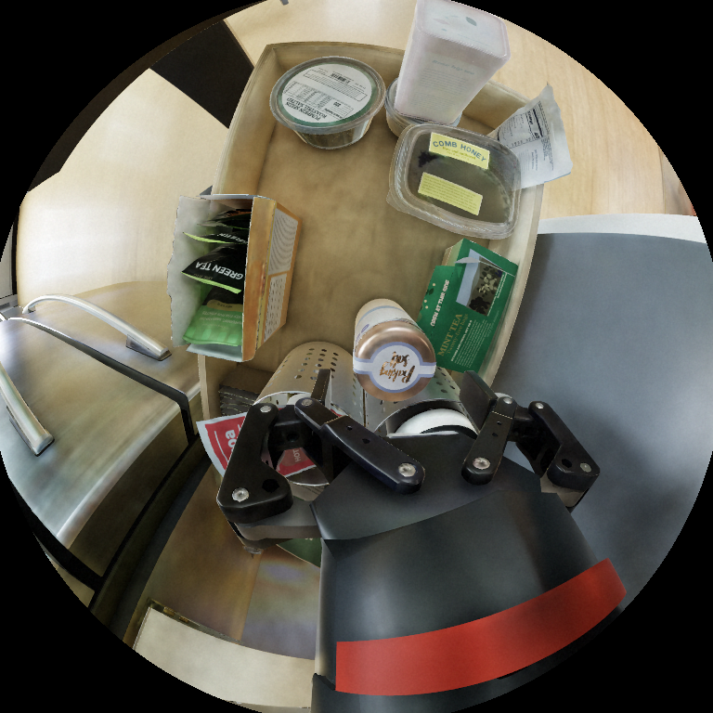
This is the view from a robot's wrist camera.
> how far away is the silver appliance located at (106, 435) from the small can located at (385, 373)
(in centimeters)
28.9 centimeters or so.
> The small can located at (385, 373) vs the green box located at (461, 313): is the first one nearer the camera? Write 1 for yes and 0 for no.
1
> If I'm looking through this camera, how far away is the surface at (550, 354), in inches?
About 7.6 inches.
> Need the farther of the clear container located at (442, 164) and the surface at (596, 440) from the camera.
I think the clear container located at (442, 164).
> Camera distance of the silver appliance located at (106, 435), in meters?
Roughly 0.161 meters.
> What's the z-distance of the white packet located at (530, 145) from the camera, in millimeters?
Its depth is about 155 millimeters.
